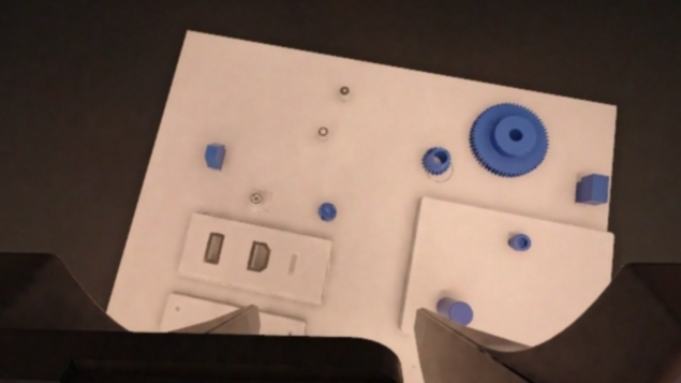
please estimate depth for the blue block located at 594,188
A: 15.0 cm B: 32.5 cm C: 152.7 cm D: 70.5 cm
B: 32.5 cm
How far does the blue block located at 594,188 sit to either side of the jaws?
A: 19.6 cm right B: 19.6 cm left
A: 19.6 cm right
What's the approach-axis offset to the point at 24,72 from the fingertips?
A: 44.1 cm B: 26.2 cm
B: 26.2 cm
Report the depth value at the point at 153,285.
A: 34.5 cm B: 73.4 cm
A: 34.5 cm
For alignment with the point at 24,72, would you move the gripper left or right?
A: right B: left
B: left
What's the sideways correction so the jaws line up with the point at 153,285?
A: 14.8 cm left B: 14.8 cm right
A: 14.8 cm left
